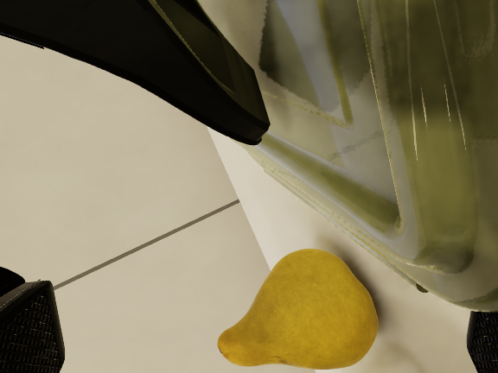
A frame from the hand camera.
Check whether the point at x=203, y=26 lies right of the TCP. No.
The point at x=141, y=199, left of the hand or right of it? left
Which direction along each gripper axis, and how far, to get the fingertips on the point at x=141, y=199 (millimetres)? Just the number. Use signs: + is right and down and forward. -138, +139, +397
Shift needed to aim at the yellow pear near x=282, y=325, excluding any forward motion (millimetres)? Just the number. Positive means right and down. +8, +100
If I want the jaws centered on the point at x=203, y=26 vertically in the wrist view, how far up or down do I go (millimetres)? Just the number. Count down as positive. -65
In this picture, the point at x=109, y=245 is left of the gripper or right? left
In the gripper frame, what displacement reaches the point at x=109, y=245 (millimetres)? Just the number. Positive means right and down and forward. -170, +182, +372
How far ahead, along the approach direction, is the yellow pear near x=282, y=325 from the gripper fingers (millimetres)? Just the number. 125
